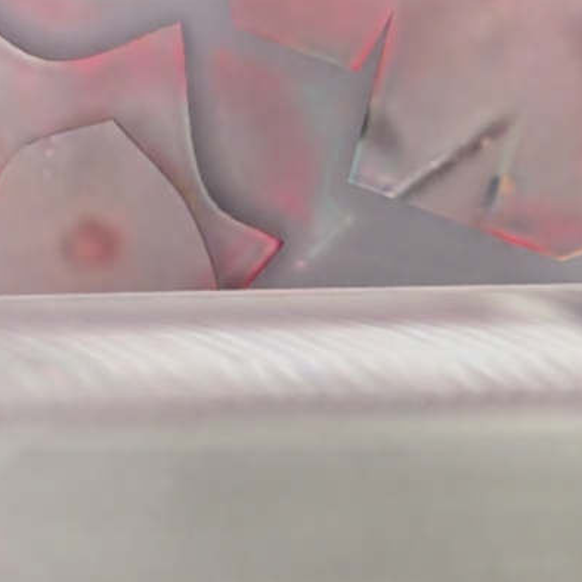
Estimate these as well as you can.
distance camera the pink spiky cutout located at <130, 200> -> Roughly 5.2 inches
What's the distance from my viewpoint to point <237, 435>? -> Roughly 2.4 inches
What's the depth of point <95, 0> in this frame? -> Roughly 4.9 inches
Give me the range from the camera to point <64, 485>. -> Roughly 2.4 inches
